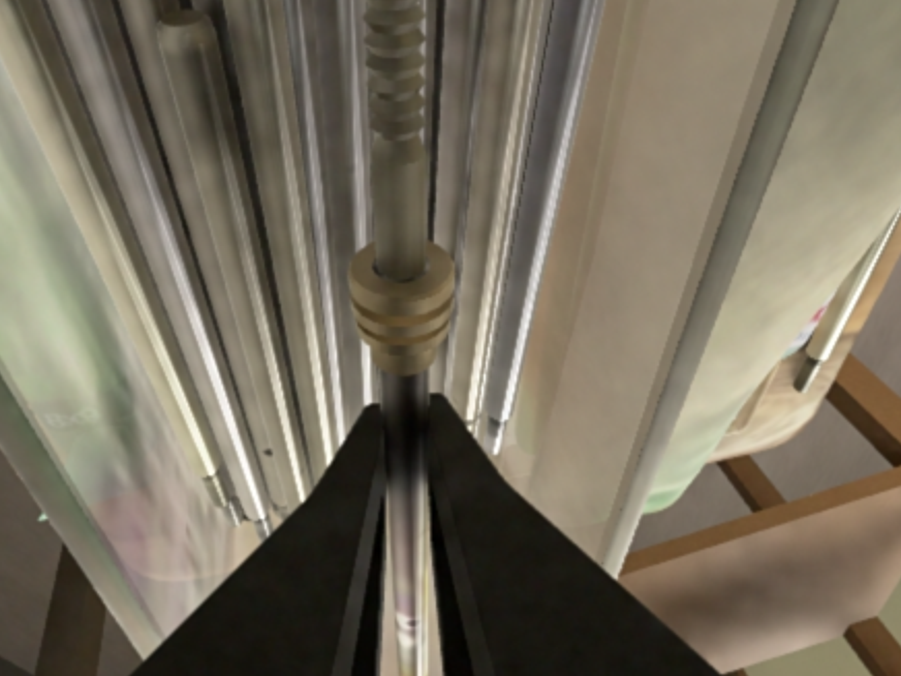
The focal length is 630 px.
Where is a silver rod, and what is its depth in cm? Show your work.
Pixel: (395, 271)
Edge pixels: (349, 298), (454, 298)
Size in pixels = 454 - 349 = 105 px
True size ≈ 1.5 cm
Depth = focal length · true size / size in pixels = 630 · 1.5 / 105 = 9.0 cm
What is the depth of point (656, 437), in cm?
11.9
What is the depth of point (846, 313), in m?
0.231
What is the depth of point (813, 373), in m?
0.252
